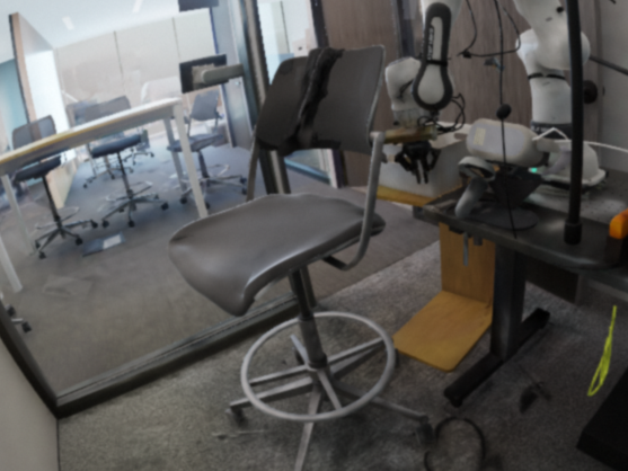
**Is pixel <416, 303> in front of the office chair near <257, 250>, as seen from the camera?**
no

**Is the dark cloth near <301, 129> in front of pixel <160, 369>, as seen from the camera?**
yes

**Is pixel <229, 430> in front of pixel <374, 161>, as seen from the camera?**
no

**Is pixel <409, 274> in front of pixel <214, 301>, as seen from the camera?**
no

**Guess how far pixel <592, 329> is from the lens. Measure in m.**
Measured from the camera, pixel <592, 329> is 1.38 meters away.

